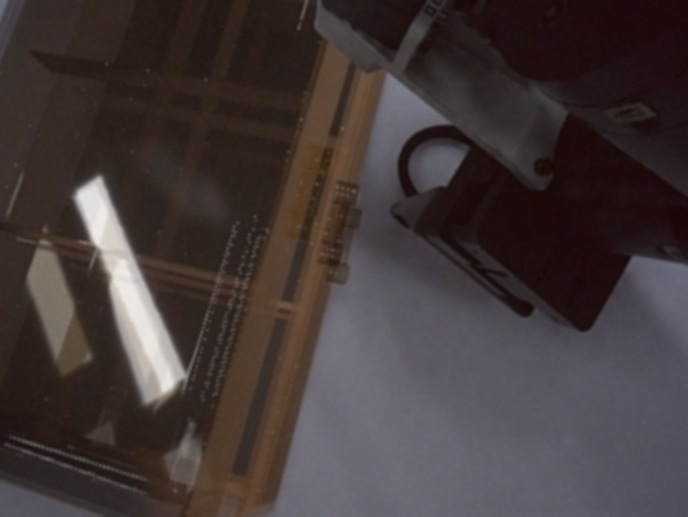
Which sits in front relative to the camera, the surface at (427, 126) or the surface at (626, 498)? The surface at (626, 498)
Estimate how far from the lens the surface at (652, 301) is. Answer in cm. 29.4 cm
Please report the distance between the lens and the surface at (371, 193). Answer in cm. 32.8 cm
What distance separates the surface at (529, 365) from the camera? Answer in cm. 29.5 cm
